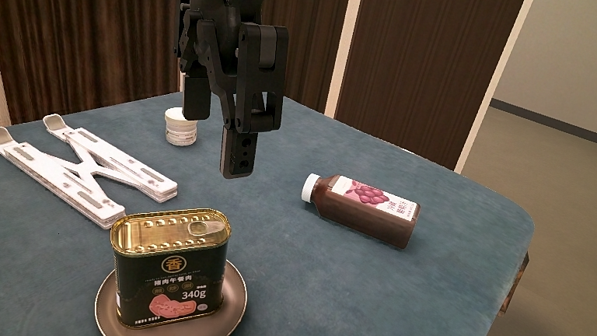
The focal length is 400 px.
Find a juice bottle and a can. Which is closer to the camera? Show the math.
Juice bottle: pixel (347, 201), depth ~ 52.8 cm
Can: pixel (192, 265), depth ~ 34.4 cm
Depths: 34.4 < 52.8
Closer to the camera: can
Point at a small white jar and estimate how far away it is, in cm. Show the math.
Position in the image: (174, 131)
Opposite edges: (165, 133), (196, 134)
Apparent span = sqrt((196 - 165)**2 + (134 - 133)**2) = 31 px
Real span ~ 4.9 cm
Depth = focal length * real span / apparent span = 400 * 4.9 / 31 = 63.2 cm
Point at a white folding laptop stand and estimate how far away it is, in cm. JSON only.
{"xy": [135, 170], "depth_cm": 55.4}
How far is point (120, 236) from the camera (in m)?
0.335
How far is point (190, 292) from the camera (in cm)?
36.0
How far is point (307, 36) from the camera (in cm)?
121.9
